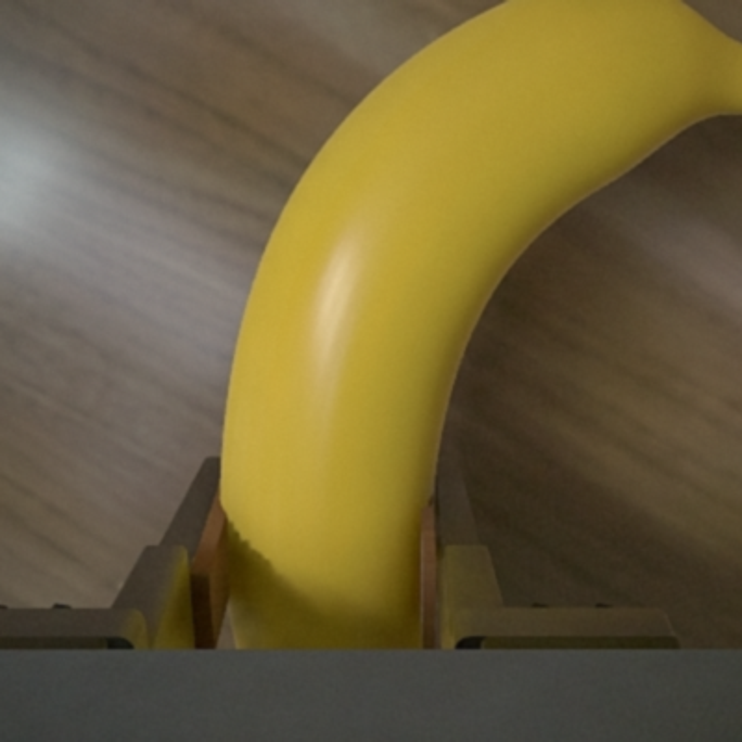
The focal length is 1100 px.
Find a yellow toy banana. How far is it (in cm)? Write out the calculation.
Pixel: (440, 210)
Endpoints: (228, 559), (704, 20)
Size in the image = √((704 - 228)² + (559 - 20)²) = 719 px
Physical size ≈ 11.5 cm
Distance from the camera = focal length × physical size / size in the image = 1100 × 11.5 / 719 = 17.6 cm
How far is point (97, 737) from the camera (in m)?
0.107
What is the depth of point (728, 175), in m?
0.244
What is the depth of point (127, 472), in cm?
24.9
